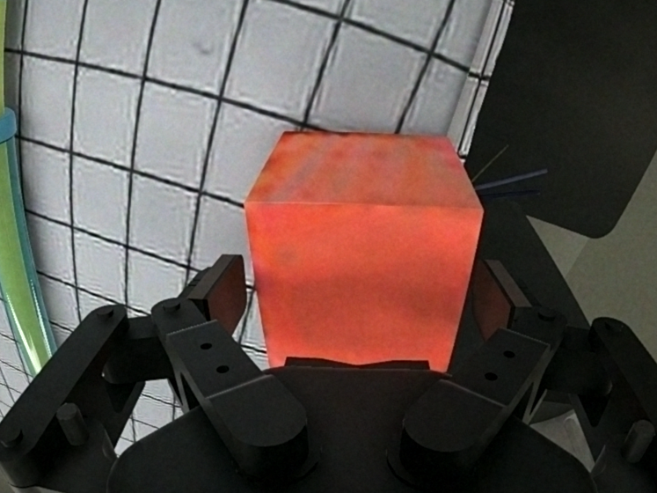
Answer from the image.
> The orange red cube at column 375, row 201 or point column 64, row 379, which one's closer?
point column 64, row 379
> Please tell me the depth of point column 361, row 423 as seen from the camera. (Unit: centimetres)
6.8 centimetres
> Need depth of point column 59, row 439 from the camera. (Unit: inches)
2.5 inches
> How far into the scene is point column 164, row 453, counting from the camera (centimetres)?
6.0 centimetres
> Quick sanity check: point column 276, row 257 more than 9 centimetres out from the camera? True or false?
true
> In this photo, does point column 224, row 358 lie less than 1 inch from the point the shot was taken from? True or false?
false
